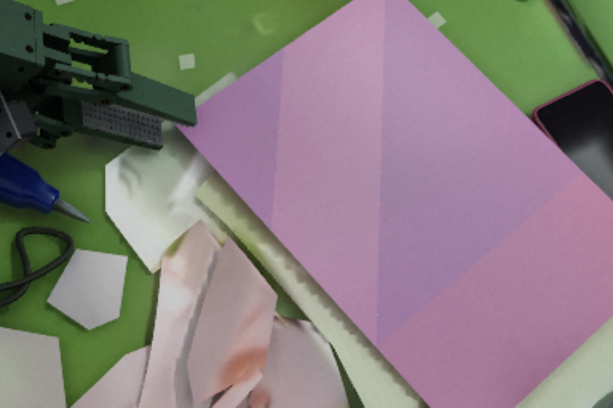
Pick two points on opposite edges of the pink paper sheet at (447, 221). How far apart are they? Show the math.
Actual size ≈ 29.6 cm
Endpoints: (285, 46), (571, 355)
Size in pixels = √((571 − 285)² + (355 − 46)²) = 421 px
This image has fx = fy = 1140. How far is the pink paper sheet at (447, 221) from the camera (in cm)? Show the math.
Distance = focal length × actual size / size in pixels = 1140 × 29.6 / 421 = 80.2 cm
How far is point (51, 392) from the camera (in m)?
0.722
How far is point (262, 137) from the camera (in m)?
0.807
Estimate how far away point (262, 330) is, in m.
0.740
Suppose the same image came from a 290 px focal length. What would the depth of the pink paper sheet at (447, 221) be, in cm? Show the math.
Distance = focal length × actual size / size in pixels = 290 × 29.6 / 421 = 20.4 cm
